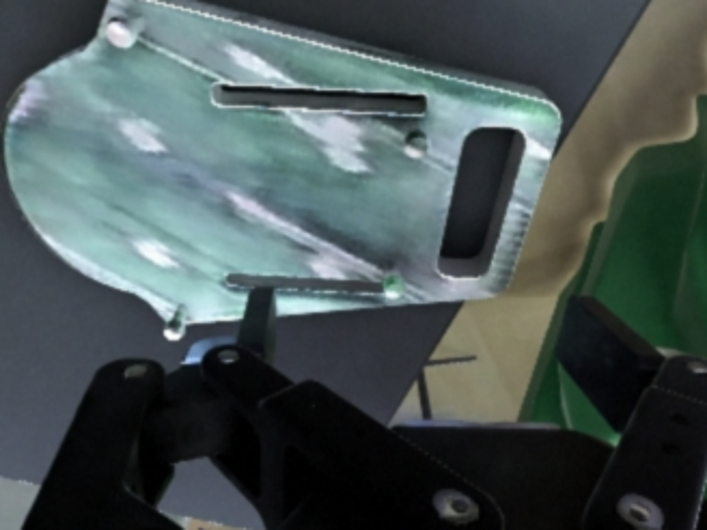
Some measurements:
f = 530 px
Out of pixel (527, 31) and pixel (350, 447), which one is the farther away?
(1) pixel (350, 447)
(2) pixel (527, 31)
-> 2
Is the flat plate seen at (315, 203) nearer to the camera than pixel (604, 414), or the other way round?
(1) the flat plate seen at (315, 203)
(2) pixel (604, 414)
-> 2
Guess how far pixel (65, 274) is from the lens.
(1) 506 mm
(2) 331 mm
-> 2
